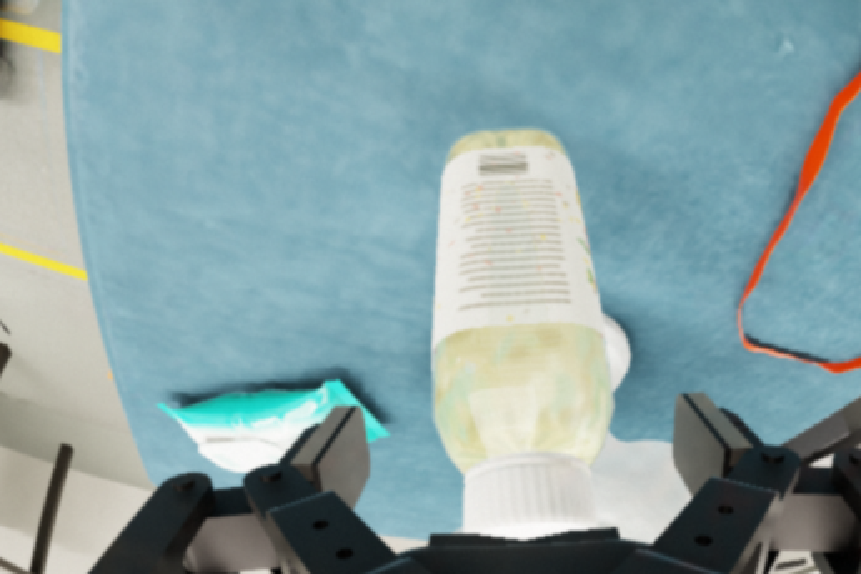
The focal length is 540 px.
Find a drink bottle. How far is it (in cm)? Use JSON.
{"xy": [485, 363], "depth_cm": 16.1}
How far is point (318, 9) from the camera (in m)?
0.188
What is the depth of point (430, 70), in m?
0.217
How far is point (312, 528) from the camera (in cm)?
7.4
